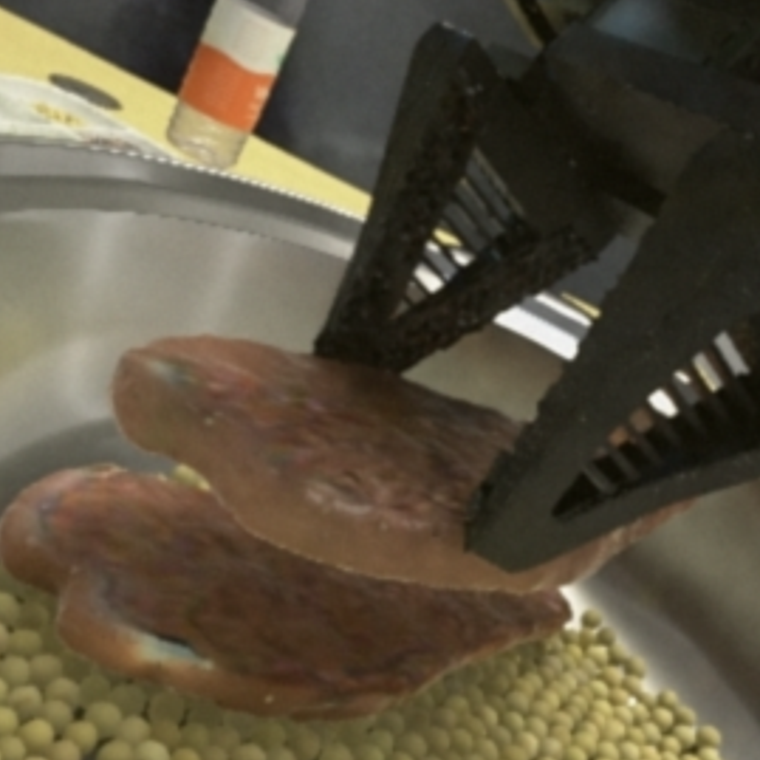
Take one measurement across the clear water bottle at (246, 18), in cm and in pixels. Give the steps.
True span ~ 6.0 cm
Endpoints: (214, 5), (291, 36)
Apparent span = sqrt((291 - 214)**2 + (36 - 5)**2) = 83 px
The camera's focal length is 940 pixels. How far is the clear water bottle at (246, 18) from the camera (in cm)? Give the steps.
Distance = focal length * true span / apparent span = 940 * 6.0 / 83 = 68.0 cm
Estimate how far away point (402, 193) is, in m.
0.199
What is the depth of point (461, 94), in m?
0.194
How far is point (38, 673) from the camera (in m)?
0.170
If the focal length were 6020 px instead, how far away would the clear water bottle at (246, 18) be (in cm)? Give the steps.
Distance = focal length * true span / apparent span = 6020 * 6.0 / 83 = 435.2 cm
